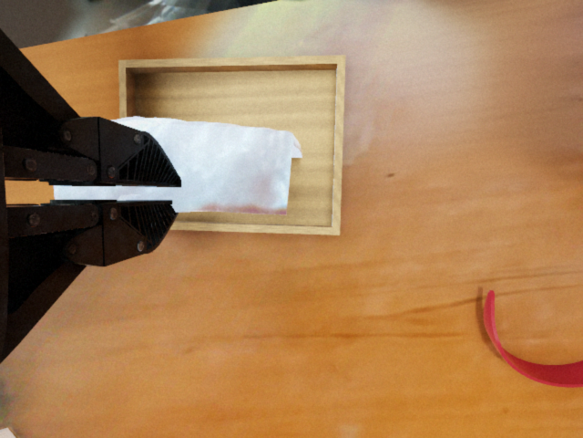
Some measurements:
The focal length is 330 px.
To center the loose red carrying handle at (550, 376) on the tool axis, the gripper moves 33 cm to the right and 18 cm down.
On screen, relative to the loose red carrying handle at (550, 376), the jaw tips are higher.
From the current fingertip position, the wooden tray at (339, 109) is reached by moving 11 cm to the right, 9 cm up and 16 cm forward.
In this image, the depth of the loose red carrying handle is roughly 34 cm.
